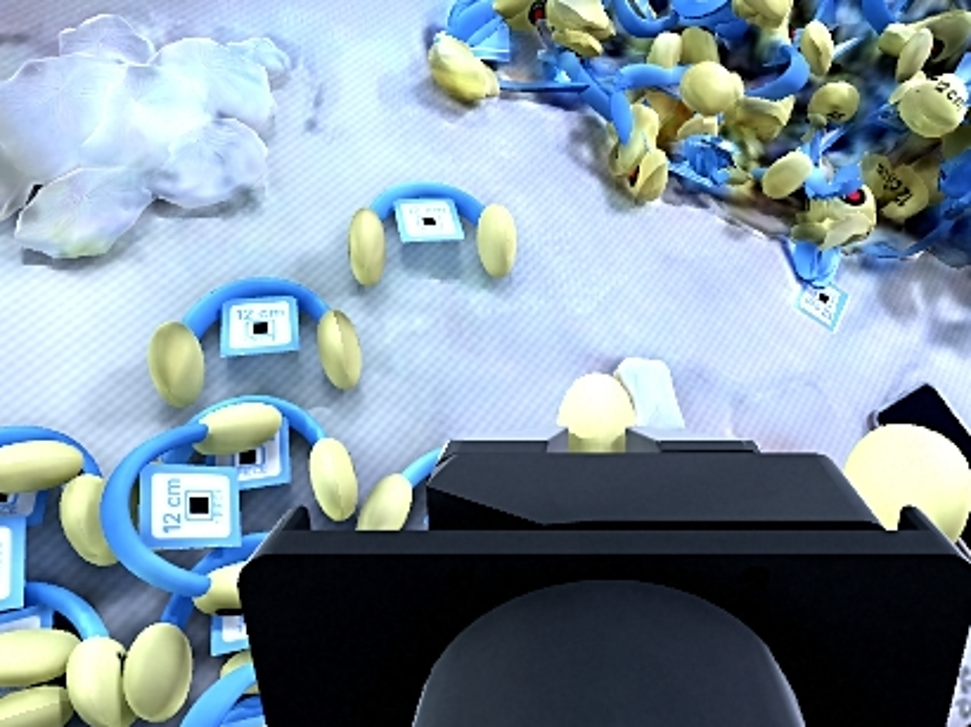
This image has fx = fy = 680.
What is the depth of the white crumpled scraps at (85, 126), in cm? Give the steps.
Actual size ≈ 12.2 cm
Edges: (56, 56), (128, 229)
Size in pixels = sqrt((128 - 56)^2 + (229 - 56)^2) = 187 px
Distance = focal length * actual size / size in pixels = 680 * 12.2 / 187 = 44.4 cm
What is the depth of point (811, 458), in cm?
11.4
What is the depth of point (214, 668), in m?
0.35
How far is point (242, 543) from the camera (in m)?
0.36
